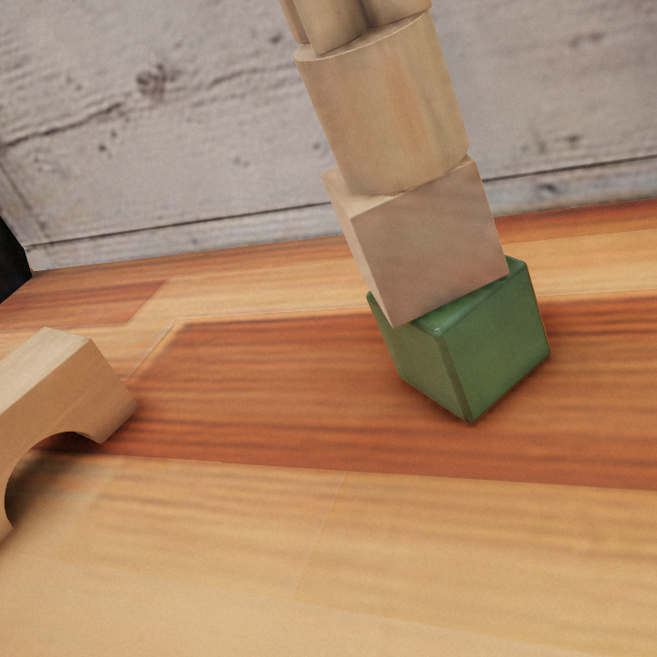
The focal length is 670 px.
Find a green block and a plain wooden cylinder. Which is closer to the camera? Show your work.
Green block: pixel (464, 355), depth ≈ 14.8 cm
Plain wooden cylinder: pixel (405, 84), depth ≈ 12.6 cm
Compare the depths: 12.6 < 14.8
Closer: plain wooden cylinder
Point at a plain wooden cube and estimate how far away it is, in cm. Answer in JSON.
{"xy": [418, 229], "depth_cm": 13.9}
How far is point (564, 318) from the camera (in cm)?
17.6
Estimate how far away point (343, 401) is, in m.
0.18
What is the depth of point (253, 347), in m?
0.22
